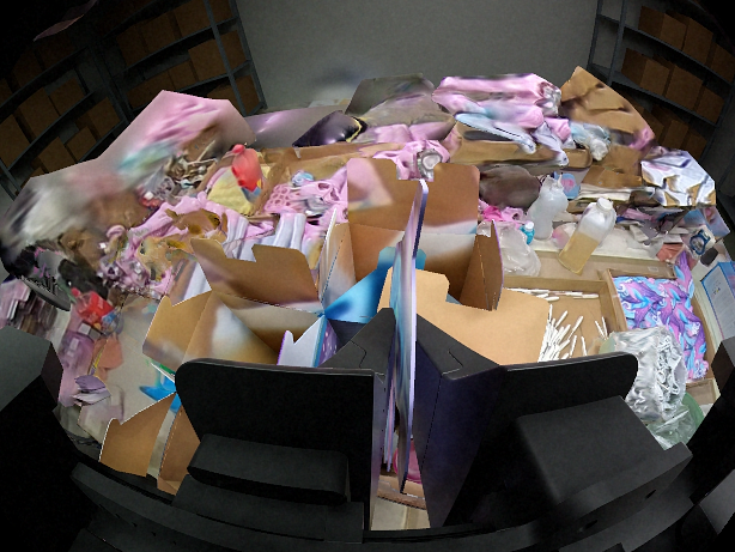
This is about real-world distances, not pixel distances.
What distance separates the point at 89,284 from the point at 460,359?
118.8cm

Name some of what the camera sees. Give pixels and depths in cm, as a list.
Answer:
- yellow liquid bottle (594, 232): 55.7 cm

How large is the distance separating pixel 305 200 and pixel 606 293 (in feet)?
2.772

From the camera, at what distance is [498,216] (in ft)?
2.612

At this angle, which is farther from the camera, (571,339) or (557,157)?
(571,339)

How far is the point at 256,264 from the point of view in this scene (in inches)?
8.46

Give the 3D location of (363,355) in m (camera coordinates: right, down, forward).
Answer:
(-0.001, 0.018, 0.066)

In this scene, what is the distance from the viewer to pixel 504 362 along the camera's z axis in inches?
7.04

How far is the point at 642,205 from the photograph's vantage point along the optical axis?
25.10 inches

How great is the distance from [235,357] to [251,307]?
74mm

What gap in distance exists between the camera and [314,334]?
8.24 inches

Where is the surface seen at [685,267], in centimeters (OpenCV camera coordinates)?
(96.2, -2.5, 54.1)

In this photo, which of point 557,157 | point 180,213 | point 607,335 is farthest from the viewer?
point 180,213

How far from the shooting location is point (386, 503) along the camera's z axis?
449 millimetres

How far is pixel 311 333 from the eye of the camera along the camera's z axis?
0.204 meters

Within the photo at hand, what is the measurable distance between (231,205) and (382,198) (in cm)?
93.1

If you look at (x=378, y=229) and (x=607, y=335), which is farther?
(x=607, y=335)

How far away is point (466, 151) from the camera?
2.196ft
